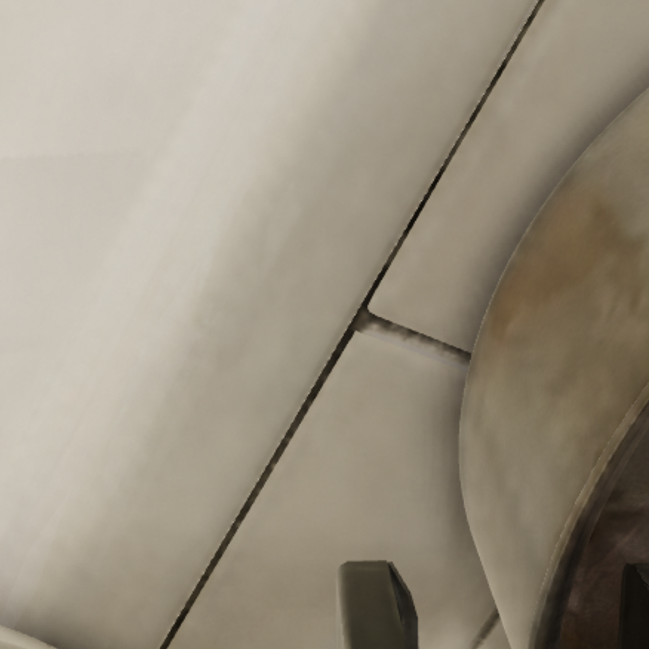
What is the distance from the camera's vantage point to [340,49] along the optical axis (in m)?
0.174

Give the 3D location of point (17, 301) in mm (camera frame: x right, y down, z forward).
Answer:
(-53, -4, 221)

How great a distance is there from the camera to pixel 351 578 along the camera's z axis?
0.159 meters

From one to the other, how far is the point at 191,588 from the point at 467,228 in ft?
0.245

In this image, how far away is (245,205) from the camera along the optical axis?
182 millimetres

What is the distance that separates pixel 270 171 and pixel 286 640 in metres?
0.088

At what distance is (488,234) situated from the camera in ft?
0.641

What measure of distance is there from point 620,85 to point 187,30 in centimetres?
6.4

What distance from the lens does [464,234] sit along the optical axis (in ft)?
0.637

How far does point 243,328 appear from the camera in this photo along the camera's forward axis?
0.190 meters

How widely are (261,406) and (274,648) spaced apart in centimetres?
5.1

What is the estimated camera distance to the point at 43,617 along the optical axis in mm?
206

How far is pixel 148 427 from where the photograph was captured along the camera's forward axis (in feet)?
0.638

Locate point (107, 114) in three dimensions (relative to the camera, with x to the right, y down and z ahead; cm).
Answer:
(-3.5, -3.4, 20.9)

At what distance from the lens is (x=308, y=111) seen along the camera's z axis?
17.7cm

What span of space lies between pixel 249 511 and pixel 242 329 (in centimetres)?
3.5

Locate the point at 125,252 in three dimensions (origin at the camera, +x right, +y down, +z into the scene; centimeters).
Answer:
(-3.0, -1.1, 19.1)

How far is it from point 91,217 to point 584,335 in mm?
82
